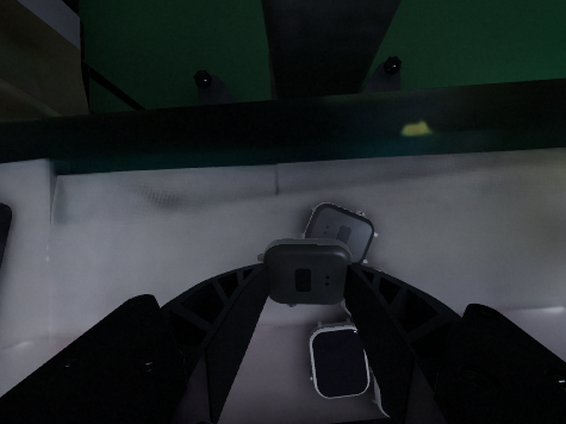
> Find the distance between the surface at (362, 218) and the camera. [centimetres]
~14.7 cm
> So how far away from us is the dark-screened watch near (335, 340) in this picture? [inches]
~5.6 in
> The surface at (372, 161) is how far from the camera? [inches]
~6.6 in
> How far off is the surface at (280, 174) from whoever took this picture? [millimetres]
~171 mm
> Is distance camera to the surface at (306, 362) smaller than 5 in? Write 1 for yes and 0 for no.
0
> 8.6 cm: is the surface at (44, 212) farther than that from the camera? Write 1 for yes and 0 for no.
1
